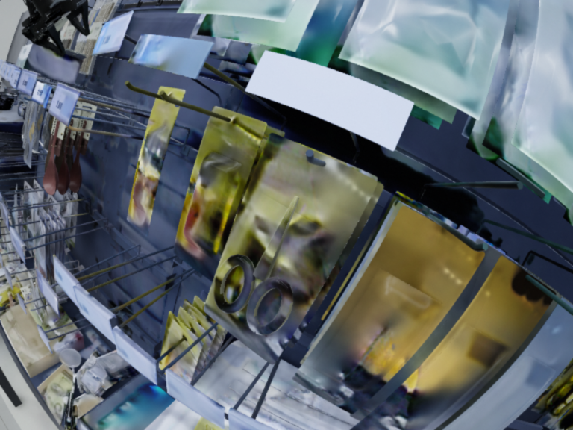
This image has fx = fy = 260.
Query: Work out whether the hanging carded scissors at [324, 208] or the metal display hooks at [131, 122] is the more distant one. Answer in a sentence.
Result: The metal display hooks sits farther back.
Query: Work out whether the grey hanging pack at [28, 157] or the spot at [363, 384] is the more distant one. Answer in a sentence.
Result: The grey hanging pack at [28, 157] sits farther back.
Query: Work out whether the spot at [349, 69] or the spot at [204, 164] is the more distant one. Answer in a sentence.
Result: The spot at [204, 164] sits farther back.
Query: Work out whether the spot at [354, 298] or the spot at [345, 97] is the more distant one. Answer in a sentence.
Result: The spot at [354, 298] sits farther back.
